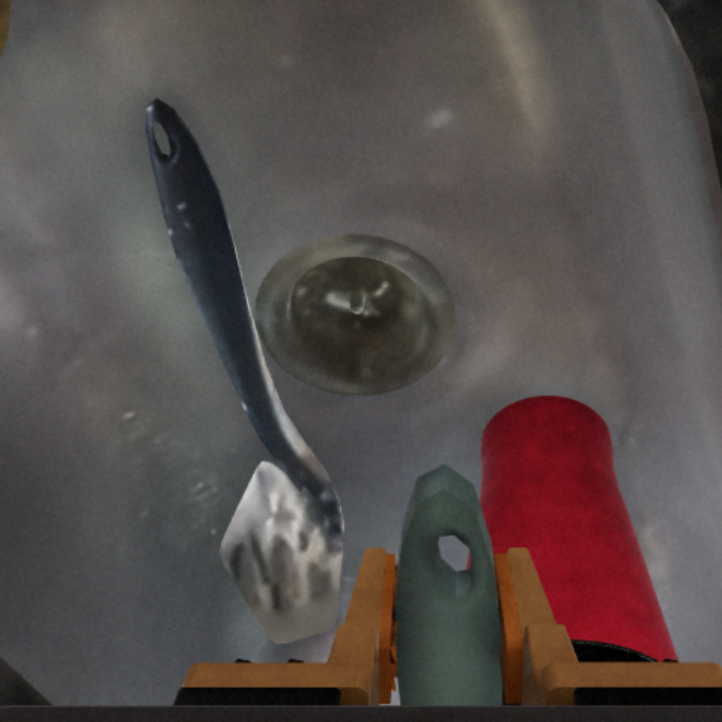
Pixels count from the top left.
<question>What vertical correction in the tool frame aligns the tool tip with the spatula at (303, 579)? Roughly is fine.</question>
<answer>Down by 0.13 meters</answer>
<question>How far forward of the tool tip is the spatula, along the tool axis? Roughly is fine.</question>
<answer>Approximately 0.23 meters</answer>
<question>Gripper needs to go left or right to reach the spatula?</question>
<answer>Left</answer>
